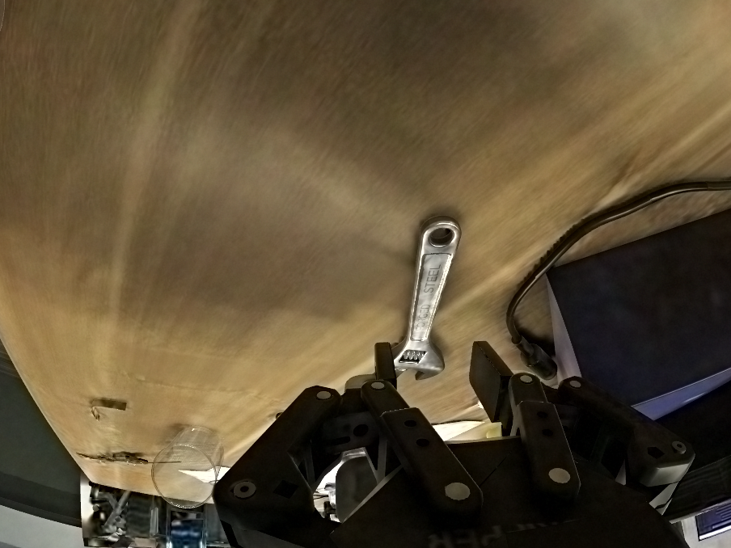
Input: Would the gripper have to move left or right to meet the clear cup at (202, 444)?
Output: left
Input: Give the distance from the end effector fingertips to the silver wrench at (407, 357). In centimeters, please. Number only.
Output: 6.8
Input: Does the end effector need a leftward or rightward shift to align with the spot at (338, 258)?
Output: left
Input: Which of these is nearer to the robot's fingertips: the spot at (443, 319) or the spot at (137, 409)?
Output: spot at (443, 319)
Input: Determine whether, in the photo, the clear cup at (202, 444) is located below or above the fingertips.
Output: below
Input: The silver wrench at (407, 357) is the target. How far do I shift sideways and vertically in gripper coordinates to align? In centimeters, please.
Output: left 0.2 / down 2.9
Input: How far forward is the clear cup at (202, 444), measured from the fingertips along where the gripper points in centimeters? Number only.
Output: 14.9
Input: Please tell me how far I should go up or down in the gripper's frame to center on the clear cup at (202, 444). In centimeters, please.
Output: down 18.0
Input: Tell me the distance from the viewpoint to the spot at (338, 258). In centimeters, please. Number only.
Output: 17.0
